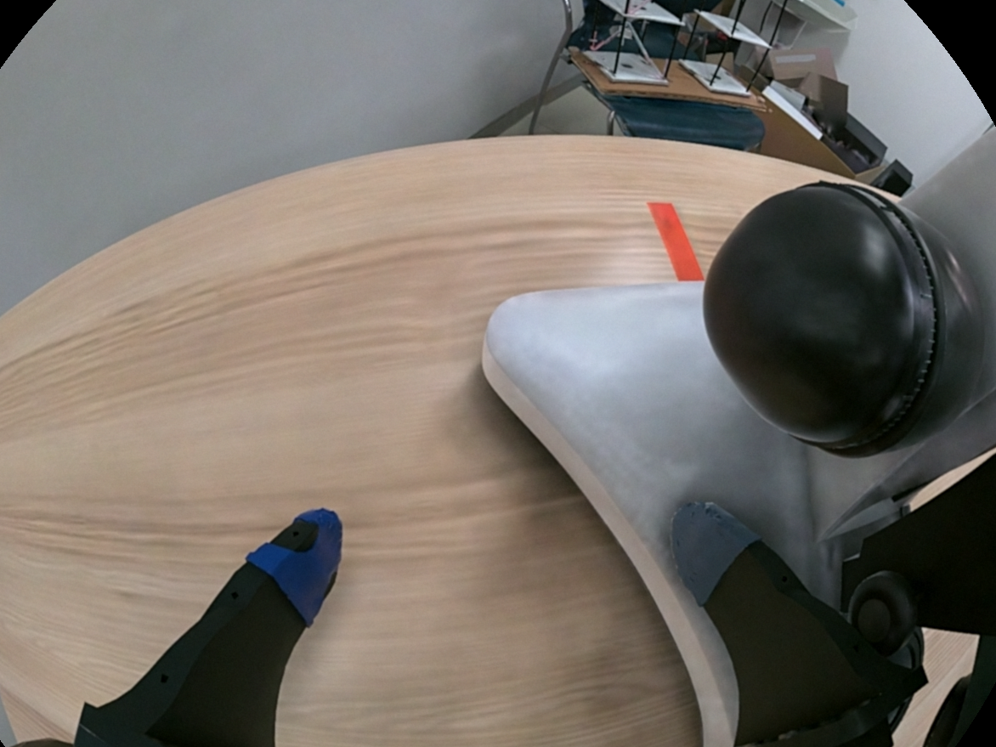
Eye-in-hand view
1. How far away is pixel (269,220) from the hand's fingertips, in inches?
8.6 in.
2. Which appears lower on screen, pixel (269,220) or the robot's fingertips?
The robot's fingertips.
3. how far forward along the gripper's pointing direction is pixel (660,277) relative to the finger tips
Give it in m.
0.124 m.
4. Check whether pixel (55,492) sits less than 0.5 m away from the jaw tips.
Yes.
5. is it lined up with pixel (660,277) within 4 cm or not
No.
